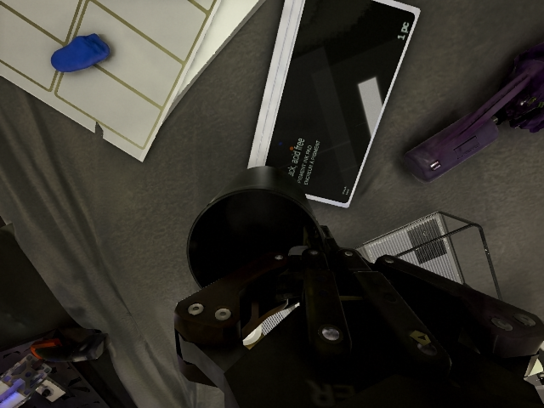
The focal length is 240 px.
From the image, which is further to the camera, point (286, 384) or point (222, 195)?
point (222, 195)

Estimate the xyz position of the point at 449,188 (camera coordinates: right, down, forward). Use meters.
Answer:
(0.207, -0.018, 0.286)

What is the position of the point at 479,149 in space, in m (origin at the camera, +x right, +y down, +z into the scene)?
(0.202, -0.053, 0.237)

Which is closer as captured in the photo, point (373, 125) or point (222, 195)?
point (222, 195)

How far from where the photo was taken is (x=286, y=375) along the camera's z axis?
0.208 feet

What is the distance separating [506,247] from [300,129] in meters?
0.302

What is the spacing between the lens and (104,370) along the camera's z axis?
14.98 inches

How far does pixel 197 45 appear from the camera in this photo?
24.0cm

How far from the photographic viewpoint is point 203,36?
0.780 ft

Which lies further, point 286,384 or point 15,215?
point 15,215

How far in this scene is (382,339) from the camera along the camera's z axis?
0.250 feet

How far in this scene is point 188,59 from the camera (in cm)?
24.4

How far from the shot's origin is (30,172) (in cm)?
28.2

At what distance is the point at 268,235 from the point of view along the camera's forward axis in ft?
0.708

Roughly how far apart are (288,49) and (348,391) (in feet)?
0.840

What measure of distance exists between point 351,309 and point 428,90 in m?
0.263

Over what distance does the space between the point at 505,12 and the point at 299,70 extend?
0.669 feet
